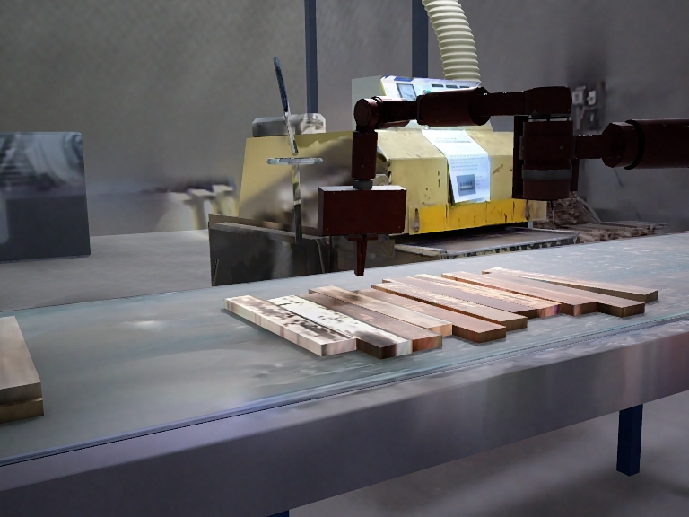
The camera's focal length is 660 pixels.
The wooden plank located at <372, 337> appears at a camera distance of 92 cm.
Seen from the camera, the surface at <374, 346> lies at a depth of 89 cm.
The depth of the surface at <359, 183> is 121 cm.
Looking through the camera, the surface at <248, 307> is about 113 cm away.
